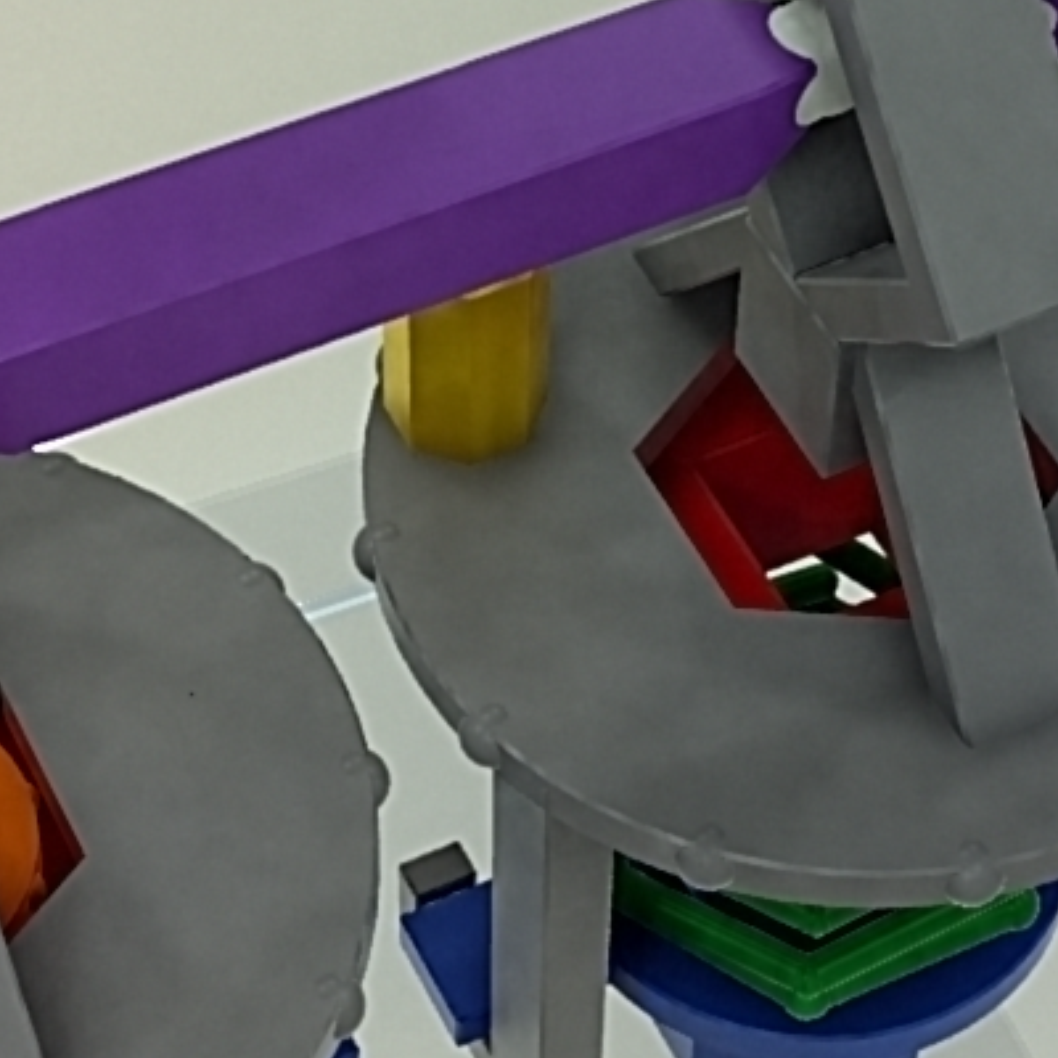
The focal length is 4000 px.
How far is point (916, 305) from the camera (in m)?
0.23
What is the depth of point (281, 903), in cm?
24.0
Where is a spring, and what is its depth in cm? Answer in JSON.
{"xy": [858, 961], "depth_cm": 27.9}
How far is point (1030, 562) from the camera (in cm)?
24.8
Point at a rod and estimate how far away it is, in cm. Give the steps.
Location: (324, 210)
Opposite edges: (325, 108), (398, 319)
Span in the image = sqrt((398 - 325)**2 + (319 - 108)**2) = 223 px
Actual span ~ 1.2 cm
Distance = focal length * actual span / span in the image = 4000 * 1.2 / 223 = 21.5 cm
